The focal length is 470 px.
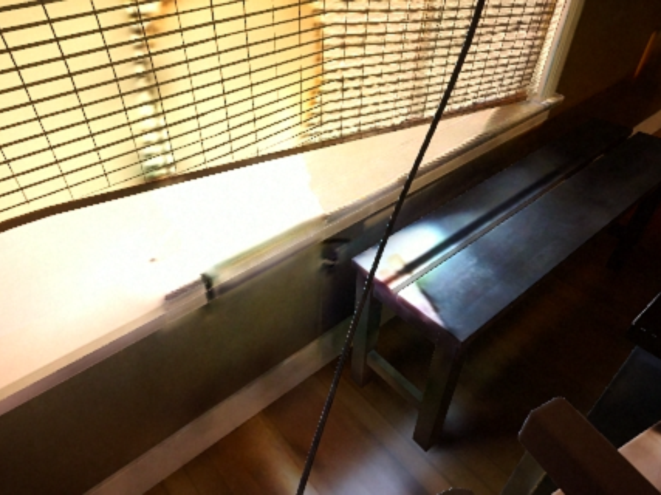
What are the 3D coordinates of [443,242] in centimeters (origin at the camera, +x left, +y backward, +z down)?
(-24.5, -102.8, -1.2)

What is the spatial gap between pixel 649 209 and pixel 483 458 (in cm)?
90.5

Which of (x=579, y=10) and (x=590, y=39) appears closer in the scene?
(x=579, y=10)

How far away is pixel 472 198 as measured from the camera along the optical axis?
115.3 centimetres

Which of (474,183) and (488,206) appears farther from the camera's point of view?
(474,183)

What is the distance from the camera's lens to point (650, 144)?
4.430 ft

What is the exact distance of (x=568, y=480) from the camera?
270 millimetres

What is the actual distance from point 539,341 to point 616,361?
0.652 ft

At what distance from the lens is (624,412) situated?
1.695ft

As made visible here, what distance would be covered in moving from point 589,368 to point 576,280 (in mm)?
355

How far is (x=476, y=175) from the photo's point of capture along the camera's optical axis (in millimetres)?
1350

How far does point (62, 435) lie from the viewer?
0.80 m

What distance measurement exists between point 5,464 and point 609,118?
213.1cm

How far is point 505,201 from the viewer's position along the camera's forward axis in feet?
3.75

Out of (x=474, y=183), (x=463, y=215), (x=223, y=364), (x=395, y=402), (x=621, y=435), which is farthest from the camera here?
(x=474, y=183)

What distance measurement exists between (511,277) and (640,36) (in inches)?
48.76

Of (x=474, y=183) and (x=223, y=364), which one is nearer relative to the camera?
(x=223, y=364)

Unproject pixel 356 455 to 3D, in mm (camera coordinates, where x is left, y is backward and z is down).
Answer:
(-62, -1112, 496)

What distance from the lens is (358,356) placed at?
1.18m

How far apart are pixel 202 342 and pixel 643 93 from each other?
2.02m

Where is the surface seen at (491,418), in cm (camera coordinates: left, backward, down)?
(-40.3, -119.2, 43.0)

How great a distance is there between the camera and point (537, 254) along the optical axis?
997 mm

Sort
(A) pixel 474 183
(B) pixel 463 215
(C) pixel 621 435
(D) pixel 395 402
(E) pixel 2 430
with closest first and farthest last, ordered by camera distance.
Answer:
(C) pixel 621 435 < (E) pixel 2 430 < (B) pixel 463 215 < (D) pixel 395 402 < (A) pixel 474 183
